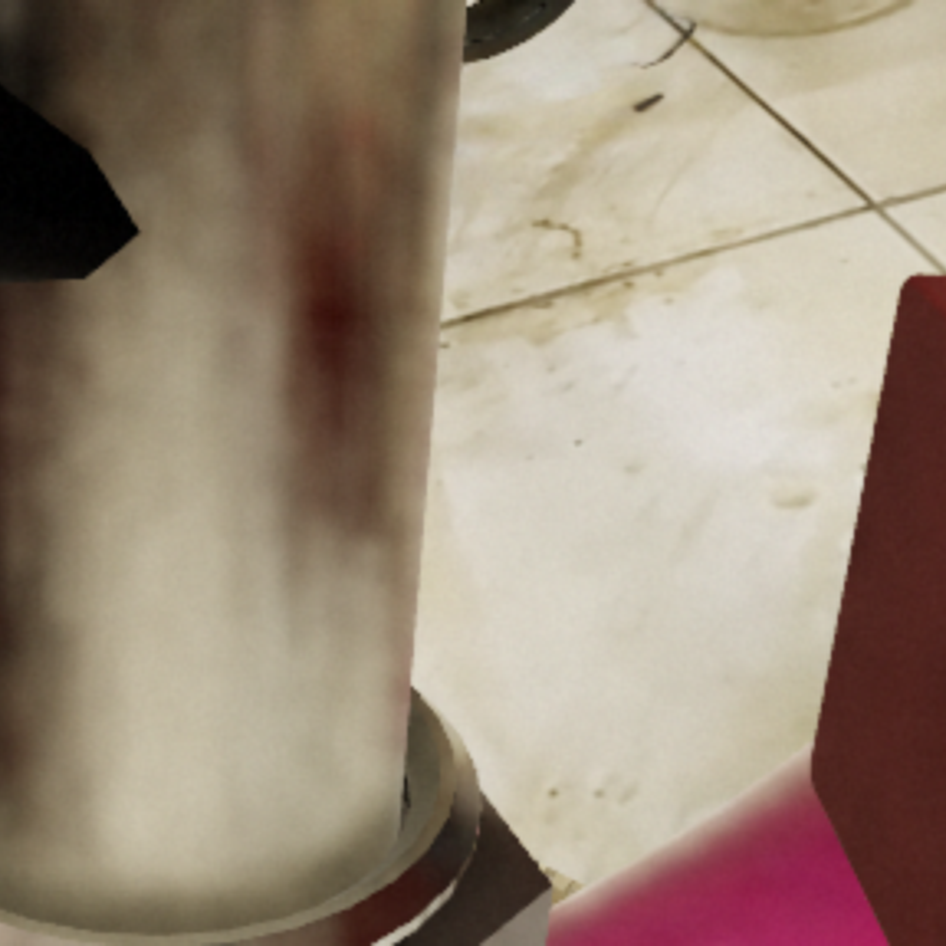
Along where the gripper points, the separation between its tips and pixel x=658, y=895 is 5.3 centimeters.
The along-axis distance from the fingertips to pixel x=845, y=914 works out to 5.4 centimeters.
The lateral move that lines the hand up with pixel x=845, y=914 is 5.2 centimeters to the right.
